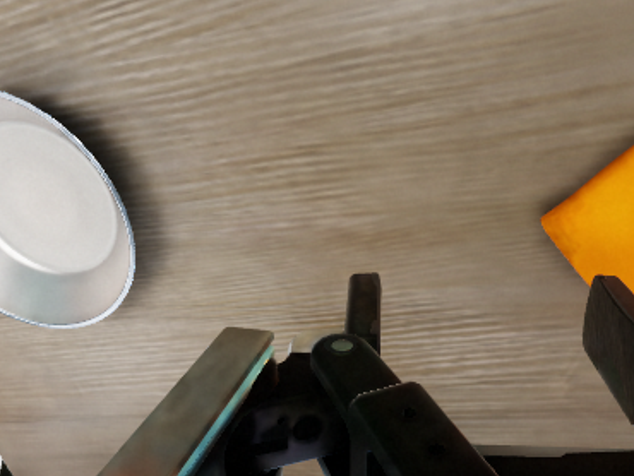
Question: What's the length of the vector from the point at 592,95 to the metal pan located at 19,185 (centimeters)? Just the number.
Answer: 29.2

Question: The metal pan located at 19,185: less than 55 cm from camera? Yes or no?
Answer: Yes.

Question: From where the camera sits, does the point at 293,345 lie nearer than the point at 415,398? Yes or no?
Answer: No.

Question: the camera and the point at 592,95 less than 50 cm apart? Yes or no?
Answer: Yes.

Question: dist the point at 415,398 to the point at 293,345 (centimeters)? Just the number.
Answer: 4.2

Question: Depth estimate for the point at 293,0, please. [centimeters] Just the number.
Answer: 25.4

Question: Who is nearer to the camera, the point at 597,43 or the point at 377,125?
Answer: point at 597,43

